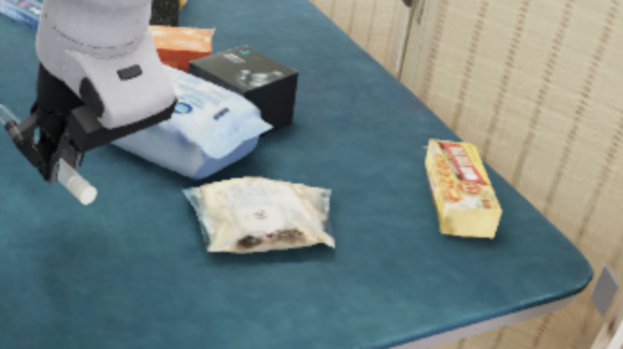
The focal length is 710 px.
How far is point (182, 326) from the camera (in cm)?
60.9
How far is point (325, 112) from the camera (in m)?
1.00
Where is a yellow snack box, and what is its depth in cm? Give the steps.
Pixel: (463, 186)
Opposite edges: (431, 195), (489, 180)
Span in the image = sqrt((489 - 431)^2 + (195 - 180)^2) = 60 px
Actual span: about 7.1 cm
Depth = focal length * actual span / span in the image = 710 * 7.1 / 60 = 84.0 cm
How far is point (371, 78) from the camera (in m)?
1.12
